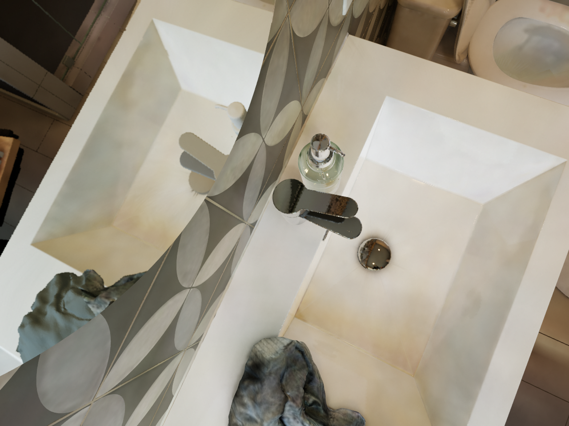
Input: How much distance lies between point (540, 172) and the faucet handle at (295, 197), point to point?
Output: around 47.5 cm
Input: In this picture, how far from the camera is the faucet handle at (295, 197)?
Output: around 47.5 cm
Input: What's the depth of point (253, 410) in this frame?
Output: around 49.8 cm
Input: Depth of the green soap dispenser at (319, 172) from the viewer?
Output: around 50.1 cm
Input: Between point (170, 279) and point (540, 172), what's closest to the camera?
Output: point (170, 279)
